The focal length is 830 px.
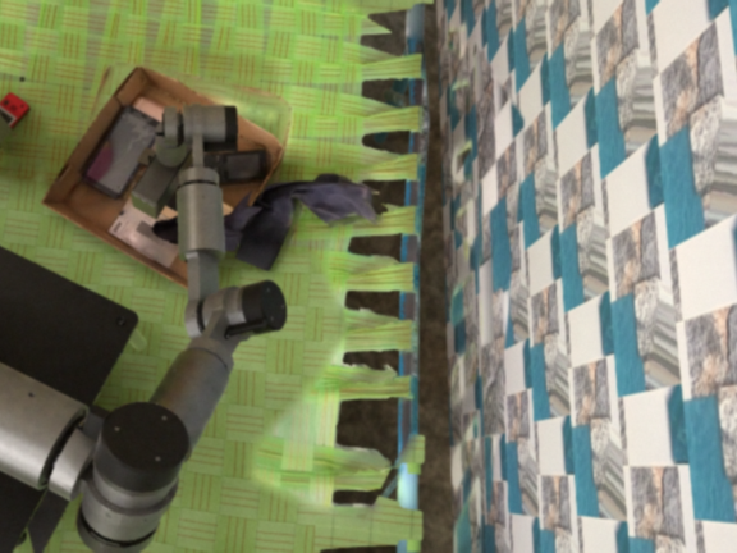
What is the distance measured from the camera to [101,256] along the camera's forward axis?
1.401 meters

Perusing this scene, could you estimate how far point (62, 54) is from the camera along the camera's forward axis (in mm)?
1475

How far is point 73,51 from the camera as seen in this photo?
147.9cm

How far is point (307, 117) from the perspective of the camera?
150.8cm

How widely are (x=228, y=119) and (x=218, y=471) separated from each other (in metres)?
0.585

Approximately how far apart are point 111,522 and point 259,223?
0.764 m

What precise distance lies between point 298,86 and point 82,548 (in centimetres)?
87.4

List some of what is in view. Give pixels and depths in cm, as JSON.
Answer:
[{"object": "cardboard box", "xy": [79, 211], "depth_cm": 141.0}, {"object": "dark smartphone", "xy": [120, 161], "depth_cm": 142.6}, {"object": "dark purple cloth", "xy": [325, 193], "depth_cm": 141.7}]

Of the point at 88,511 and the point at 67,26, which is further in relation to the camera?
the point at 67,26

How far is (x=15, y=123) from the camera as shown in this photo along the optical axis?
1.425m

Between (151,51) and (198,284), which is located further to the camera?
(151,51)

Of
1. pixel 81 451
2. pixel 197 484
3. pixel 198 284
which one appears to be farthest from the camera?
pixel 197 484

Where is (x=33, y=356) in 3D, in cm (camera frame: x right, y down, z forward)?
(-41.9, 10.0, 102.2)

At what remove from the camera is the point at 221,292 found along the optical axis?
3.280 ft

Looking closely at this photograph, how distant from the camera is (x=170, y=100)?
1479 millimetres

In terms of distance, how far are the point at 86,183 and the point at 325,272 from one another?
444 millimetres

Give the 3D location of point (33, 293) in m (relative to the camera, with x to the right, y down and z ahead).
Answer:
(-0.427, 0.022, 1.039)

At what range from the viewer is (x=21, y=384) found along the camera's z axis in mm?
708
